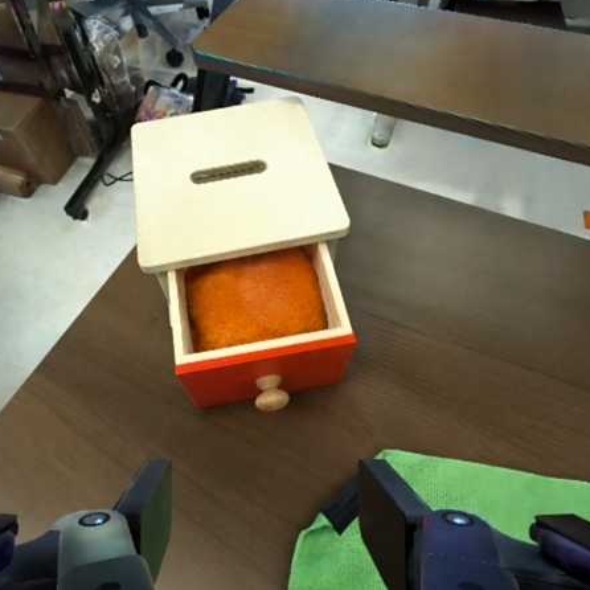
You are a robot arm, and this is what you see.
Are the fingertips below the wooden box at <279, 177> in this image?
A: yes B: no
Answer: A
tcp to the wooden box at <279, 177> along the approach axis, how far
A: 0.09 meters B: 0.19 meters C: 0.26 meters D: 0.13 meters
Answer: B
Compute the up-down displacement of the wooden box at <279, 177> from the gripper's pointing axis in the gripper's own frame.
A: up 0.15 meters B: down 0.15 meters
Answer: A
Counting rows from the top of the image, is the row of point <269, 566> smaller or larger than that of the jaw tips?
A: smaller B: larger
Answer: B
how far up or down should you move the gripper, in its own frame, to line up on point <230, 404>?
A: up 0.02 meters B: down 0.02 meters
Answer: B
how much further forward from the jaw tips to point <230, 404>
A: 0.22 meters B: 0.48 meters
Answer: A
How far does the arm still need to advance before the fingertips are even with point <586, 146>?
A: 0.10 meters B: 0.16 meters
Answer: B
